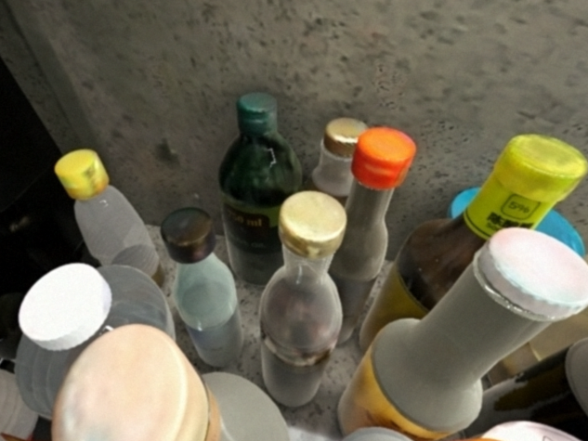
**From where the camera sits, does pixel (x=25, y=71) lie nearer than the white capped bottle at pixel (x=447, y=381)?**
no

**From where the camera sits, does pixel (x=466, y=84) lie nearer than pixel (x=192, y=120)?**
yes

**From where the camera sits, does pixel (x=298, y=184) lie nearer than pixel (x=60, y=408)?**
no

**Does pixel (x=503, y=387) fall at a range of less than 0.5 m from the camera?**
yes

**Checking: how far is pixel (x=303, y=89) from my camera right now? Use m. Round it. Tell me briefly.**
The distance from the camera to pixel (x=303, y=89) is 0.25 m.

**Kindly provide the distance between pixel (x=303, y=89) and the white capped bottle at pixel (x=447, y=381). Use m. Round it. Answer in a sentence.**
The segment joining pixel (x=303, y=89) and the white capped bottle at pixel (x=447, y=381) has a length of 0.21 m.

